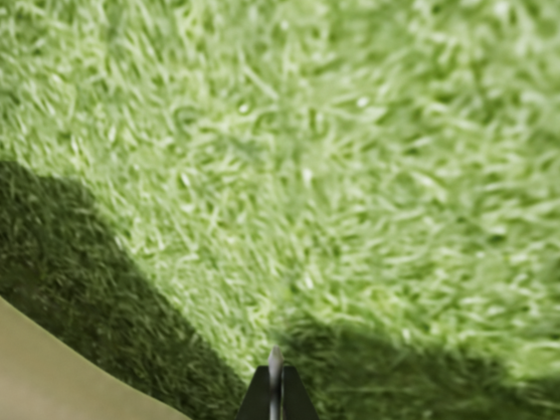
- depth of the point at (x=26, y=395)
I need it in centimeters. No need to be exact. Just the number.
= 10
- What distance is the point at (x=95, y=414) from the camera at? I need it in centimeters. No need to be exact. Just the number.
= 11
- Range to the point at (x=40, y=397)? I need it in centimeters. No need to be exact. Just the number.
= 10
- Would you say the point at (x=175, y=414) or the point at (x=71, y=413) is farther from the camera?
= point at (x=175, y=414)
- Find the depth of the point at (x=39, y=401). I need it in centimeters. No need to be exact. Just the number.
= 10
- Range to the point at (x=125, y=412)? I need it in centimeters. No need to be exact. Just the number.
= 12
